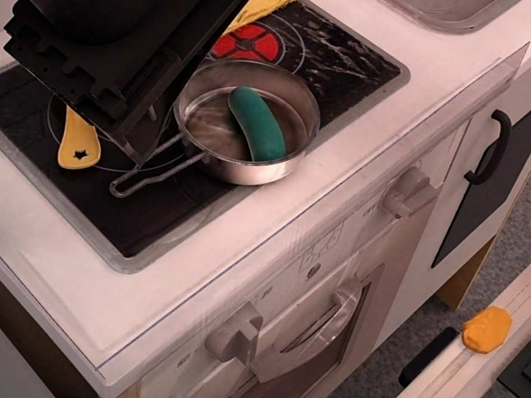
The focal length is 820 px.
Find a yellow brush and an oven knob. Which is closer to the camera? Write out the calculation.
Yellow brush: at (76, 141), depth ≈ 54.4 cm
Oven knob: at (404, 202), depth ≈ 60.9 cm
Depths: 54.4 < 60.9
Closer to the camera: yellow brush
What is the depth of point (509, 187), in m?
0.94
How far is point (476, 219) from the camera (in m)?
0.91
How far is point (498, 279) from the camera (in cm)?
126.9
